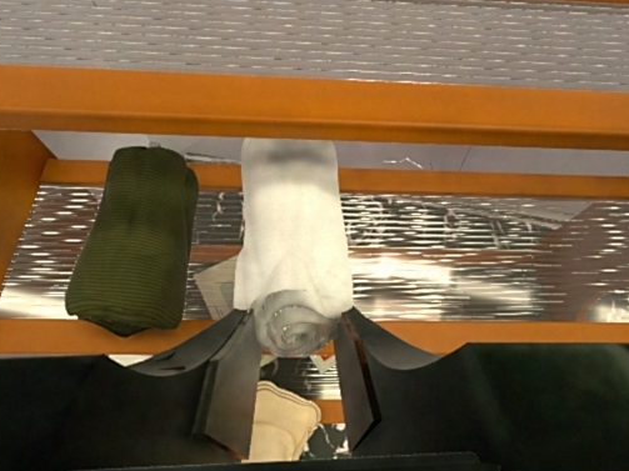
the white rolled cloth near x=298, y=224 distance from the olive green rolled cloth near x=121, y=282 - 9.3cm
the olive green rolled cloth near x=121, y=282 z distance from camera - 15.3cm
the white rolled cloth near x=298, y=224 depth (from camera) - 12.1cm
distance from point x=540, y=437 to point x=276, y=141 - 13.6cm
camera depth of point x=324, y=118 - 10.6cm
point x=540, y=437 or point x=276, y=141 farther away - point x=276, y=141
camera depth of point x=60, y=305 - 20.4cm
